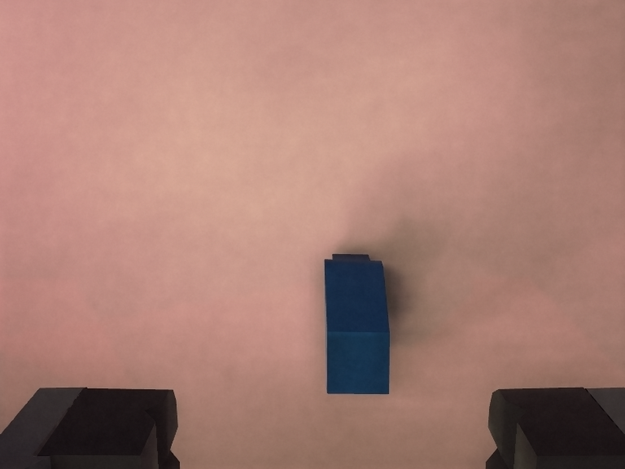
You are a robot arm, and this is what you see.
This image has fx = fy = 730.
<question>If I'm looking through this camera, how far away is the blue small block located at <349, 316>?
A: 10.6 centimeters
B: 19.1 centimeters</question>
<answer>A</answer>
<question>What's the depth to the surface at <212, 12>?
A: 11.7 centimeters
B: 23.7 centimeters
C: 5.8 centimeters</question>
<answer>A</answer>
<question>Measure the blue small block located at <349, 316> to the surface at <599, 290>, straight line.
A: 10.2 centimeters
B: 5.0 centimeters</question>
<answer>B</answer>
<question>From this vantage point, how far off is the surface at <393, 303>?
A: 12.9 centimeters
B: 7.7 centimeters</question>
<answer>A</answer>
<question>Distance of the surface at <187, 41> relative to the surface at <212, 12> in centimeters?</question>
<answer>0.6 centimeters.</answer>
